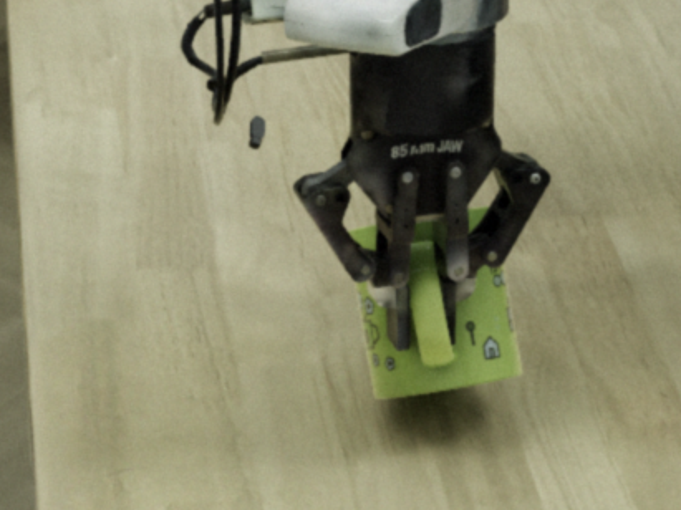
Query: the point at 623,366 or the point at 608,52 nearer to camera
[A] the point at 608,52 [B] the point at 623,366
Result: [B] the point at 623,366
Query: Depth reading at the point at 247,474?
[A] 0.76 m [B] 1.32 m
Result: [B] 1.32 m
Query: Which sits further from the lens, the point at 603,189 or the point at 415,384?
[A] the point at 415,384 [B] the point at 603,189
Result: [B] the point at 603,189
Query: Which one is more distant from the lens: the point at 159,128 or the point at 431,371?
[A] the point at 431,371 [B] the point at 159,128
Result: [B] the point at 159,128
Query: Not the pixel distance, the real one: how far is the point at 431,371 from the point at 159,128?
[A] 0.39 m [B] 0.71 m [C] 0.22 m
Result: [A] 0.39 m
